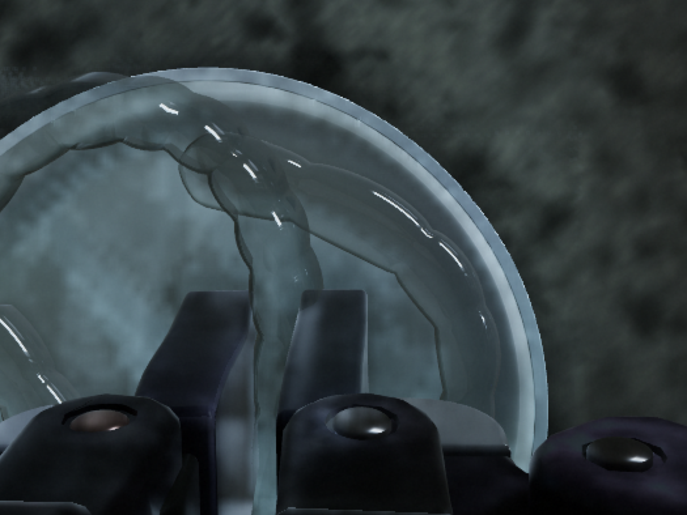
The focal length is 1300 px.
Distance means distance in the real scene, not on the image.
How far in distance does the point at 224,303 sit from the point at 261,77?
3.3 cm

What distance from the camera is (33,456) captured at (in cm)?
8.9

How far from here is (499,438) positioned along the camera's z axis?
10.5 cm

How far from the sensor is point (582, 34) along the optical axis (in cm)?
17.0

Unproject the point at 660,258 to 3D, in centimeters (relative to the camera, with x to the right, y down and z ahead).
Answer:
(4.2, 0.0, 17.0)

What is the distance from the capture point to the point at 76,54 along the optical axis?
0.174 metres

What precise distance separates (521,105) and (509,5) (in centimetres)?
1.3

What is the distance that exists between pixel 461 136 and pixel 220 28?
35mm

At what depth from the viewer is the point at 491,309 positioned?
0.549ft

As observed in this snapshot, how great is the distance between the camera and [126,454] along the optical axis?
0.293 feet

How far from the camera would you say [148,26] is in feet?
0.570

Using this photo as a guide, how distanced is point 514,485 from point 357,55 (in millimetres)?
88

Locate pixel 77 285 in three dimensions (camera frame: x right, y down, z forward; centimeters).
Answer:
(-3.5, 0.4, 17.2)

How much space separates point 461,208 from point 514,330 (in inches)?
0.71

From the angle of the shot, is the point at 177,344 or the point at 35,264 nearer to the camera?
the point at 177,344

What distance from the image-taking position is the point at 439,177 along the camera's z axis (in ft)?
0.501

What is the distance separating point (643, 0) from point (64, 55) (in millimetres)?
77

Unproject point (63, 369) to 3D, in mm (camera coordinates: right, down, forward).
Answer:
(-37, 15, 172)

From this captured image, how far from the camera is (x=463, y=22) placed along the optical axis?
0.171 meters
